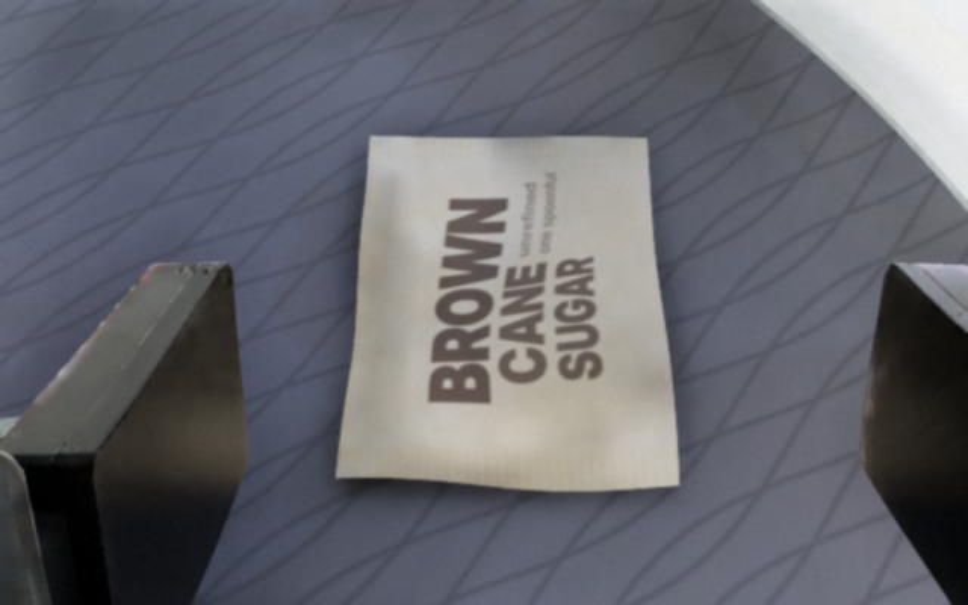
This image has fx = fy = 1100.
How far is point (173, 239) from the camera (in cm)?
17.8
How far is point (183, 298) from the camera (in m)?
0.091
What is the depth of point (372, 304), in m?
0.171
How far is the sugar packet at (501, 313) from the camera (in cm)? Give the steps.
Real size: about 4.7 cm
Edge pixels: (356, 313), (663, 313)
Size in pixels = 663 - 356 = 307 px
Depth = focal length * real size / size in pixels = 1100 * 4.7 / 307 = 16.8 cm
